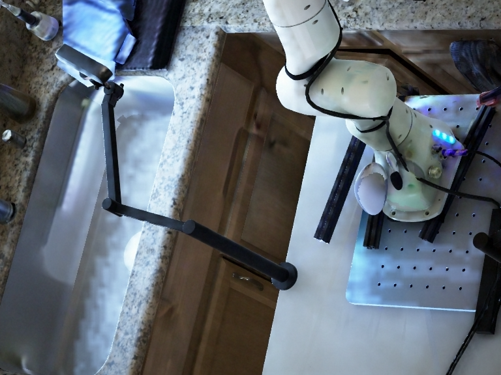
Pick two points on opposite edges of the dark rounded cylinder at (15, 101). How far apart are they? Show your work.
Real size ≈ 7.1 cm
Opposite edges: (8, 117), (21, 91)
Size in the image = √((21 - 8)² + (117 - 91)²) = 29 px
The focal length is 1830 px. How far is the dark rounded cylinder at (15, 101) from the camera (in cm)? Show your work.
Distance from the camera = focal length × real size / size in the image = 1830 × 7.1 / 29 = 448.0 cm
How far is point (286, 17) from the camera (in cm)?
333.9
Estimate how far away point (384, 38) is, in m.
4.20
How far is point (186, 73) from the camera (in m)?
4.27
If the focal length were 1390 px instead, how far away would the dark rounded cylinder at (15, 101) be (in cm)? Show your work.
Distance from the camera = focal length × real size / size in the image = 1390 × 7.1 / 29 = 340.3 cm
